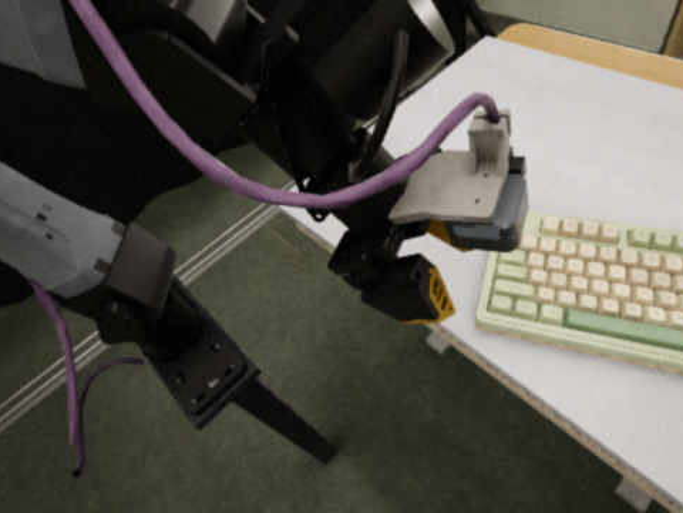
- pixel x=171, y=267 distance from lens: 42 centimetres
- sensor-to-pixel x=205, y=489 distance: 102 centimetres
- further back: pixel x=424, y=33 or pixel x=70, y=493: pixel x=70, y=493
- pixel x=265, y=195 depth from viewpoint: 15 centimetres
